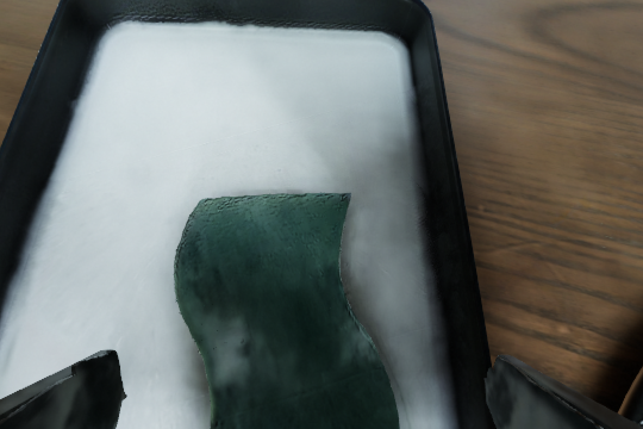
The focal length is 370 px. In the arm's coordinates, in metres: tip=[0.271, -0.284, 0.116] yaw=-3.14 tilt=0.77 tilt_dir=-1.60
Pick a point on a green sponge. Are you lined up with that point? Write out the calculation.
Green sponge: pixel (329, 365)
Going straight down, the gripper lands at: (307, 372)
Error right in the image ~ 0.007 m
Error up in the image ~ 0.002 m
Image right, in the arm's axes = (cos(yaw), sin(yaw)) = (cos(-3.14), sin(-3.14)) = (-1.000, -0.002)
Image up, in the arm's axes = (-sin(yaw), cos(yaw)) = (0.002, -1.000)
Move = error right * image right + error up * image up = 0.007 * (-1.000, -0.002) + 0.002 * (0.002, -1.000) = (-0.007, -0.002) m
New position = tip + move = (0.271, -0.284) + (-0.007, -0.002) = (0.264, -0.286) m
Distance to move = sqrt((-0.007)**2 + (-0.002)**2) = 0.007 m
Lined up (within 0.02 m)? 0.007 < 0.02, so yes
